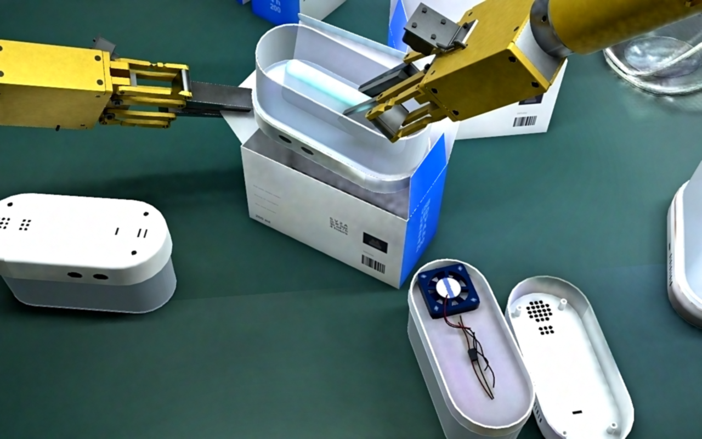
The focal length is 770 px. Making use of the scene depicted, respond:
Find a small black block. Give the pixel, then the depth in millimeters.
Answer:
(473, 353), 668 millimeters

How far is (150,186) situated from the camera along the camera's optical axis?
87.4 cm

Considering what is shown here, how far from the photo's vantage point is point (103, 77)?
0.665m

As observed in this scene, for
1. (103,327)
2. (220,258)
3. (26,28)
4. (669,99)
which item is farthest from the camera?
(26,28)

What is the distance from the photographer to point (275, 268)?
80.6cm

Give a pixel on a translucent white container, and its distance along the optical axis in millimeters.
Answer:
[312, 155], 721 millimeters

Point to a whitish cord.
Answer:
(609,55)

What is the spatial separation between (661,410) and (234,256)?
0.445 meters

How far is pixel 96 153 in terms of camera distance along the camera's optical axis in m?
0.905

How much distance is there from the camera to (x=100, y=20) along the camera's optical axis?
1.062 metres

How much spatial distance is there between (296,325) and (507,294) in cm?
21.7

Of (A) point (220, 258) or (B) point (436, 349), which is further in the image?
(A) point (220, 258)

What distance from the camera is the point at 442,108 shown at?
55.7cm

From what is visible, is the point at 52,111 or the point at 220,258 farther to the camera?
the point at 220,258

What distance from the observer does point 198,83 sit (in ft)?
2.423

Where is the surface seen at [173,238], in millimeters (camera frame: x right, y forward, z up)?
(-191, 829, -20)

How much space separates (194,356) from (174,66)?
27.5 centimetres

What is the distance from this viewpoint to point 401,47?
841 millimetres

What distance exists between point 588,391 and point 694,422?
0.319ft

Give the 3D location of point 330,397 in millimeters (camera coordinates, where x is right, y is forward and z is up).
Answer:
(-19, 716, -165)
